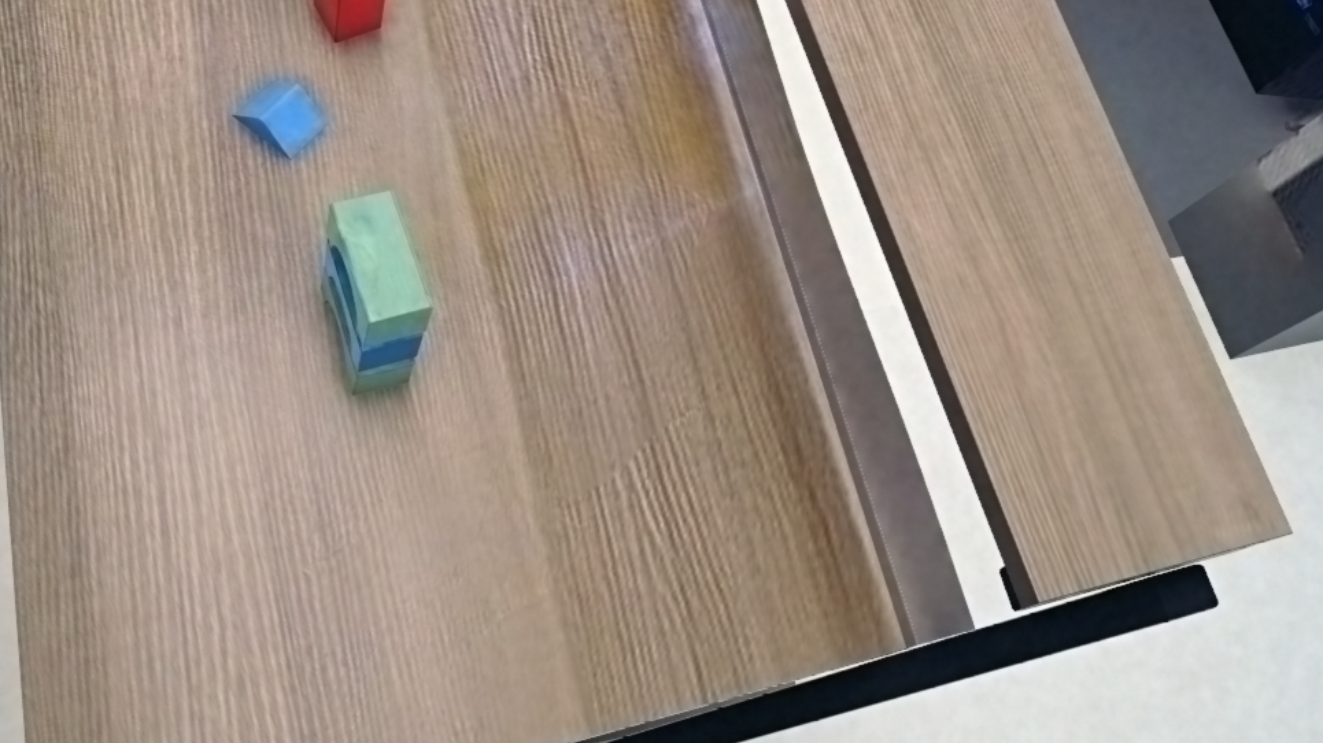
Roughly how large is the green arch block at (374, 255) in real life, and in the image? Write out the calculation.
Actual span ≈ 6.7 cm
Opposite edges: (356, 197), (401, 337)
Span in the image = sqrt((401 - 356)^2 + (337 - 197)^2) = 147 px
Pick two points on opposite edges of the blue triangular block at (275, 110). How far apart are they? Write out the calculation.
Actual span ≈ 3.9 cm
Opposite edges: (257, 91), (306, 143)
Span in the image = sqrt((306 - 257)^2 + (143 - 91)^2) = 71 px
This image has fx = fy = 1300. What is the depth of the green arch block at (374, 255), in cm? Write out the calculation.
Distance = focal length * actual span / span in the image = 1300 * 6.7 / 147 = 59.3 cm
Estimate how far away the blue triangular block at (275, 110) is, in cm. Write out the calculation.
Distance = focal length * actual span / span in the image = 1300 * 3.9 / 71 = 71.4 cm
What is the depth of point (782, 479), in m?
0.682
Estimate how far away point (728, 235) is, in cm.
73.9
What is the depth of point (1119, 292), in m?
0.626
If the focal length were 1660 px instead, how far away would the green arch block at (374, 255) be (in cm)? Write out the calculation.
Distance = focal length * actual span / span in the image = 1660 * 6.7 / 147 = 75.7 cm
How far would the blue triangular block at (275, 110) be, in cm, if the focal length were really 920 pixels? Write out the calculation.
Distance = focal length * actual span / span in the image = 920 * 3.9 / 71 = 50.5 cm
